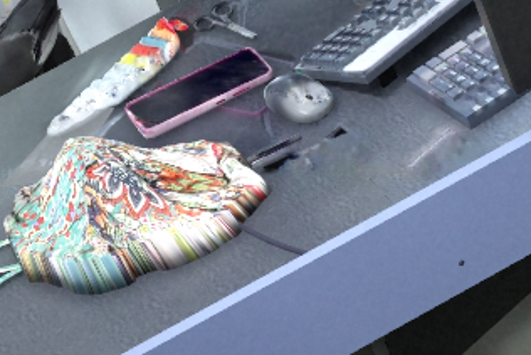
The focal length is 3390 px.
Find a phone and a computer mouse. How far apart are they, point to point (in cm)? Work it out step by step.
Phone: at (226, 79), depth ≈ 421.5 cm
Computer mouse: at (298, 93), depth ≈ 410.5 cm
Offset across the image ≈ 9.2 cm
Depth offset = 421.5 − 410.5 = 11.0 cm
Straight-line distance = √(offset across the image² + depth offset²) = √(9.2² + 11.0²) = 14.3 cm
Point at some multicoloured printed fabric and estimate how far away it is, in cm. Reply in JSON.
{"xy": [91, 212], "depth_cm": 397.3}
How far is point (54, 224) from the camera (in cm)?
400.0
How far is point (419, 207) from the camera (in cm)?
370.5
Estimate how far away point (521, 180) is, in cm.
374.5
